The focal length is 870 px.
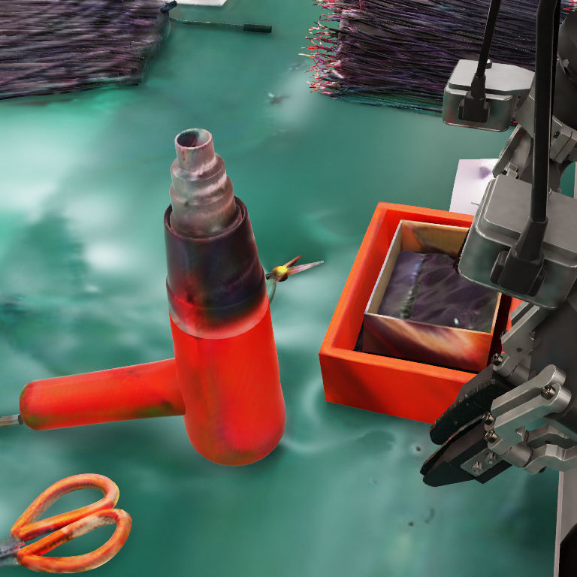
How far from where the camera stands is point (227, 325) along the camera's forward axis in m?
0.515

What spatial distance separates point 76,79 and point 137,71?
72 mm

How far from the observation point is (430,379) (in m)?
0.583

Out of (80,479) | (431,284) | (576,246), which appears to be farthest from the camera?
(431,284)

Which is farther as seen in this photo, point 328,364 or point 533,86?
point 328,364

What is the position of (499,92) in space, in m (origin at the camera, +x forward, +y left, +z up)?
(0.518, -0.126, 0.118)

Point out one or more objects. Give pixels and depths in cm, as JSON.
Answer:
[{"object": "red heat gun", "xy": [233, 376], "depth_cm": 54.1}, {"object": "orange scissors", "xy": [80, 519], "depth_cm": 56.9}, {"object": "cardboard box", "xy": [439, 345], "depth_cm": 62.8}]

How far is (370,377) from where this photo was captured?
60.3 cm

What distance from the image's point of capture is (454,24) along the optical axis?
3.142 ft

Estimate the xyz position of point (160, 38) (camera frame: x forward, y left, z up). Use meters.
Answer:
(1.081, 0.160, 0.312)

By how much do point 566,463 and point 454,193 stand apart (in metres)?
0.497

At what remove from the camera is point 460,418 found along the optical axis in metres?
0.423

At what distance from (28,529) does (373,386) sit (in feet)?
0.820

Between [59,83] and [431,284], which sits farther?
[59,83]

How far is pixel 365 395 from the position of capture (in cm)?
62.0

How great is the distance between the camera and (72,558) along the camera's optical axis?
545 mm

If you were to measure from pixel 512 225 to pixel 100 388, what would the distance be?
14.28 inches

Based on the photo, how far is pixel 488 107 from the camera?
517 mm
